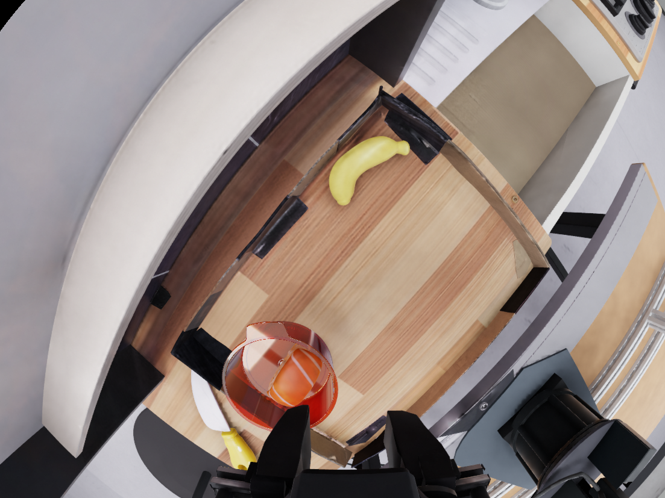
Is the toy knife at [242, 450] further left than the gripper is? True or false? True
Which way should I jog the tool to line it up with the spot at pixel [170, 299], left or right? Left
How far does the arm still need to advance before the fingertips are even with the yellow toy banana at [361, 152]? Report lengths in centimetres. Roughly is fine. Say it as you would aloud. Eight centimetres
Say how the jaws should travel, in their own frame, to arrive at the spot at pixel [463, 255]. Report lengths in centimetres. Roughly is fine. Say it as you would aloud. Right: nine centimetres, then up: seven centimetres, then forward: eleven centimetres
